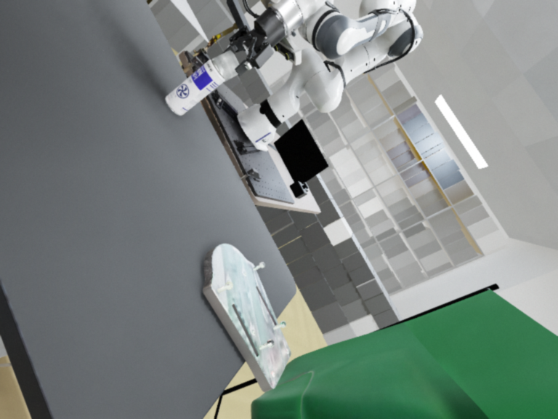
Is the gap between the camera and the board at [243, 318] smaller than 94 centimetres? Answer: yes
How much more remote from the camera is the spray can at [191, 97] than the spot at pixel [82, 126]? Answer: 28.3 centimetres
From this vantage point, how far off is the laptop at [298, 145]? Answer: 165.5 centimetres
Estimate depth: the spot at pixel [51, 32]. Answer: 47.9 centimetres
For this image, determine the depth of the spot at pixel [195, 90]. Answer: 70.2 centimetres
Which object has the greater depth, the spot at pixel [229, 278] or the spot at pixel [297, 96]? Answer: the spot at pixel [297, 96]
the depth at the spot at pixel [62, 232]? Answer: 31.9 centimetres
